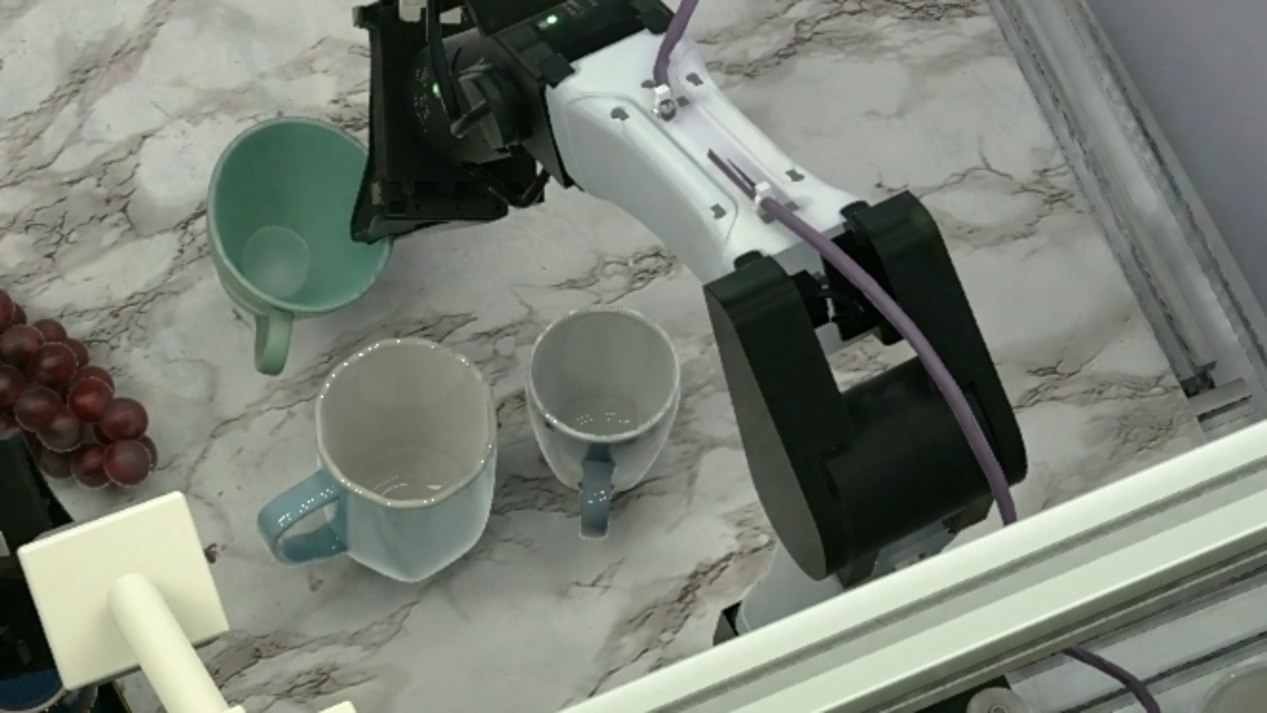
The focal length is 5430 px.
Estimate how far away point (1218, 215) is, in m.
2.632
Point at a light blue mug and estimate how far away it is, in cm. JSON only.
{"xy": [415, 406], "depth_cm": 246.9}
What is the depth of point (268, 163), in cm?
247.3
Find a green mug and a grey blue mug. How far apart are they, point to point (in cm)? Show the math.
Green mug: at (281, 224), depth ≈ 249.6 cm
Grey blue mug: at (612, 352), depth ≈ 249.5 cm
Gap in the image plane ≈ 16.3 cm
Depth gap = 249.6 − 249.5 = 0.1 cm
Straight-line distance = √(gap in the image plane² + depth gap²) = √(16.3² + 0.1²) = 16.3 cm
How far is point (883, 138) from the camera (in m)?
2.607
